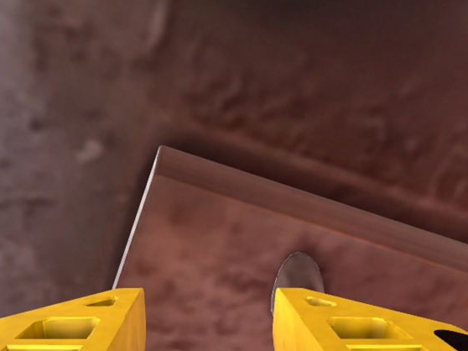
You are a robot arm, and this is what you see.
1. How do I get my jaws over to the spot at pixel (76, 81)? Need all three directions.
1.8 in to the left, 1.1 in up and 3.6 in forward in the gripper frame.
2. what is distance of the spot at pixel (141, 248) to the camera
About 6.9 in.
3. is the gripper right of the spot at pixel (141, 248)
yes
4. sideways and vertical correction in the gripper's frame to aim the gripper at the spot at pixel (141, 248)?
To line the gripper up with the spot at pixel (141, 248) in its own frame, it should move 0.9 in to the left and 0.9 in down.
